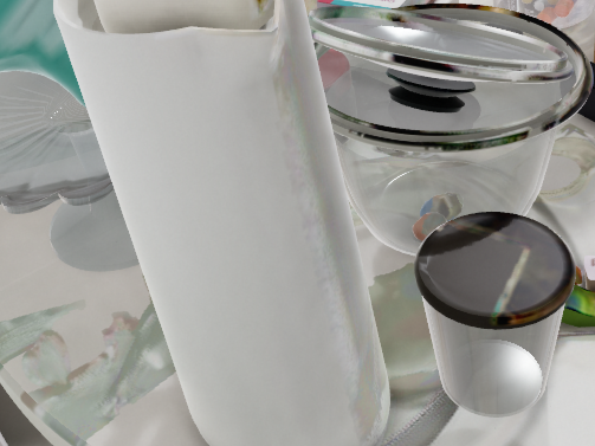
[request] Which sits in front relative to the camera, the white thermos jug at (211,155) or the dark lid jar at (505,314)?
1. the white thermos jug
2. the dark lid jar
[reply] 1. the white thermos jug
[request] How far is the glass pot lid at (456,56) from me, looking through this camera?
1. 7.5 cm
2. 41.7 cm
3. 13.3 cm
4. 23.5 cm
[reply] 2. 41.7 cm
[request] What's the range from the camera to the point at (486,253)?
1. 41.3 cm
2. 19.6 cm
3. 9.3 cm
4. 4.4 cm
[reply] 1. 41.3 cm
